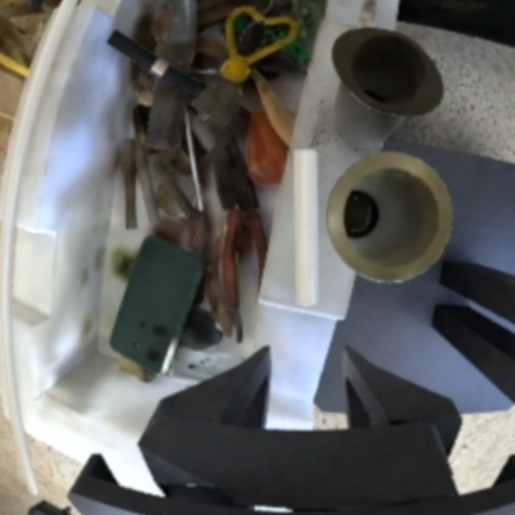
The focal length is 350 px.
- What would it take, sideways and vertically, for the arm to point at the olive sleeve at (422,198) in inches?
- Right: 2.1 inches, up: 2.8 inches.
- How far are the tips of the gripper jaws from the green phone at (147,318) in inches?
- About 11.5 inches.
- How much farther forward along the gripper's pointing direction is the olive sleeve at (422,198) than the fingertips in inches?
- About 0.7 inches.
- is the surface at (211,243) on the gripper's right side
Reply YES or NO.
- NO.
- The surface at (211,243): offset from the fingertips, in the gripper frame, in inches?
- Left: 4.5 inches, down: 1.2 inches, forward: 10.1 inches.
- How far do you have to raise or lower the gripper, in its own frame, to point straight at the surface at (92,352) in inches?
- Down: 7.2 inches.
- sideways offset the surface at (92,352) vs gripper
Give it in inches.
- Left: 11.8 inches.
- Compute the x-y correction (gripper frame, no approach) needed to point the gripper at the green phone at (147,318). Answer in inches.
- Left: 7.4 inches, down: 4.2 inches.
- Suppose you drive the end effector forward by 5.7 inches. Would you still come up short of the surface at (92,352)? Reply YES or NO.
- YES.
